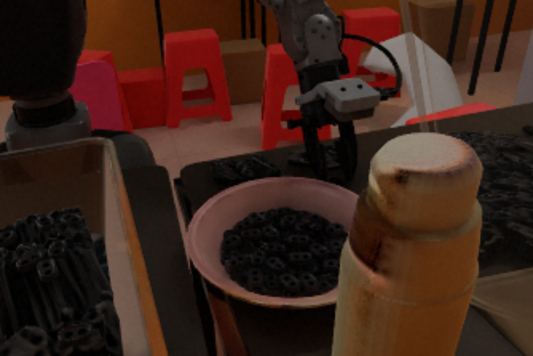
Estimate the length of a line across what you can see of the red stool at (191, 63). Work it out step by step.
True size ≈ 43.4 cm
Endpoints: (187, 30), (199, 116)
Apparent size = √((199 - 187)² + (116 - 30)²) = 87 px
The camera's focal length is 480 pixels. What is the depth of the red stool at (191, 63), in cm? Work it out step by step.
Depth = focal length × true size / apparent size = 480 × 43.4 / 87 = 239.4 cm
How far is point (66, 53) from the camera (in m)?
0.674
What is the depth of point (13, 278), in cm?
36.3
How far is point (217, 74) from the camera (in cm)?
241.8
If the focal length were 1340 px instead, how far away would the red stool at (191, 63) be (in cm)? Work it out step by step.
Depth = focal length × true size / apparent size = 1340 × 43.4 / 87 = 668.5 cm
